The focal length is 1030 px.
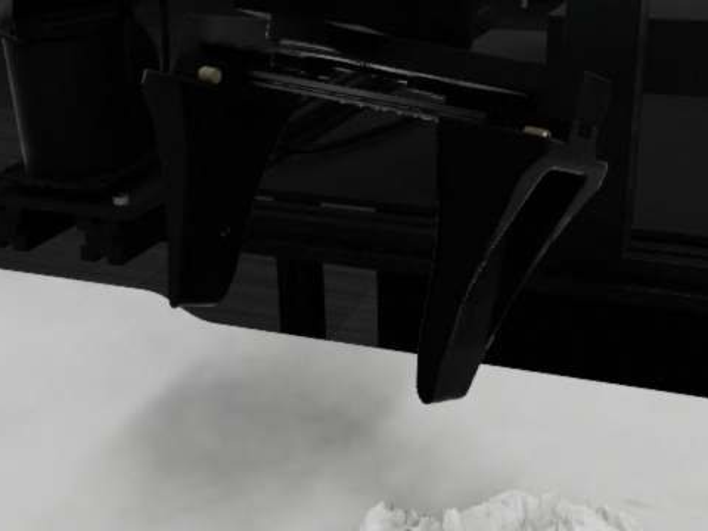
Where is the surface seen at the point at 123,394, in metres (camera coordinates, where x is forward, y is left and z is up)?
(0.432, 0.097, -0.054)

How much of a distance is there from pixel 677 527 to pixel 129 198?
1.262ft

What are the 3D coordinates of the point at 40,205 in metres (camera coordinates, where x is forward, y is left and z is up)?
(0.626, 0.191, 0.036)

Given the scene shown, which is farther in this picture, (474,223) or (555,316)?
(555,316)

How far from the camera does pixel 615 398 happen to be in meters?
0.43

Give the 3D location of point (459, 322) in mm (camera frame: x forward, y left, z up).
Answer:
(279, -28, -15)

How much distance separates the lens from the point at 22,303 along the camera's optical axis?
51.5 centimetres

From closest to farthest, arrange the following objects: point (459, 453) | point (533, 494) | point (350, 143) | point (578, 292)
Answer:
point (533, 494)
point (459, 453)
point (578, 292)
point (350, 143)

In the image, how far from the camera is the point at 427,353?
278mm

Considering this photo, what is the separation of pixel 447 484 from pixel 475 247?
0.14 m

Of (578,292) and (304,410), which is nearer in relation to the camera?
(304,410)

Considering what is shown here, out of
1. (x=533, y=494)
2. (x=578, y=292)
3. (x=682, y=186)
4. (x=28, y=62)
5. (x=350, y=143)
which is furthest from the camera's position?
(x=350, y=143)

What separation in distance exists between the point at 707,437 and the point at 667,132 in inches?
19.16

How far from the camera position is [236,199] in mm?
344

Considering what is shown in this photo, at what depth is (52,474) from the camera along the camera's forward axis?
38.0 centimetres

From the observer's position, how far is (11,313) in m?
0.51

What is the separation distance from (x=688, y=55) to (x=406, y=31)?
0.73m

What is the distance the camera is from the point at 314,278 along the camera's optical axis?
2.897ft

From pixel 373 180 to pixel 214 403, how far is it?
0.35m

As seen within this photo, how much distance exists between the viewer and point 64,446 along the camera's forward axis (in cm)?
39.7

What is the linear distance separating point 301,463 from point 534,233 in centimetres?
14.6

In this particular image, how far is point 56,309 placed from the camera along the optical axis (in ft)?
1.67
